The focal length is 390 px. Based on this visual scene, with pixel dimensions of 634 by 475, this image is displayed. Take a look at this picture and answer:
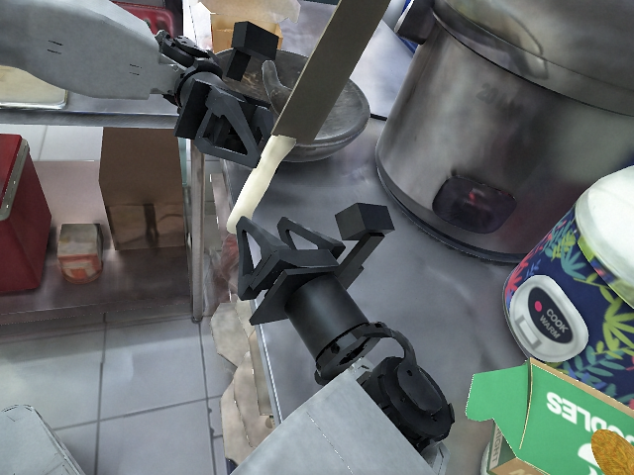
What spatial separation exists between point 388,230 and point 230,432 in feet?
3.218

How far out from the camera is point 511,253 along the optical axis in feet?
2.282

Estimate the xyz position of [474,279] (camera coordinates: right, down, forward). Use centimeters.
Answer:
(26.4, 7.1, 66.1)

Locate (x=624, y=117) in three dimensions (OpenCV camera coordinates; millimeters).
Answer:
(384, -150, 491)

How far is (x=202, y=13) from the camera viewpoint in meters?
1.149

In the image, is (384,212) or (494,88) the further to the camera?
(494,88)

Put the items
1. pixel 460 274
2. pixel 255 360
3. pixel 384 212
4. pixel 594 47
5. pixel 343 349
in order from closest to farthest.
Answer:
pixel 343 349 → pixel 384 212 → pixel 594 47 → pixel 460 274 → pixel 255 360

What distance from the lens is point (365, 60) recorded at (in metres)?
1.178

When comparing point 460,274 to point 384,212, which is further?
point 460,274

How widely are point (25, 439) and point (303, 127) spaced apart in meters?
0.964

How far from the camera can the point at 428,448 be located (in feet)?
0.890

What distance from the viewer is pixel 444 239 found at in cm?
69.1

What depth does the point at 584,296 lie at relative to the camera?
1.563ft

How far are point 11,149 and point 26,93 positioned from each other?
1.655 feet

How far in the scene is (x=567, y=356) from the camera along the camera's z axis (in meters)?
0.502

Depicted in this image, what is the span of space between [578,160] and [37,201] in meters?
1.425

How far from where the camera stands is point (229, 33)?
0.952 meters
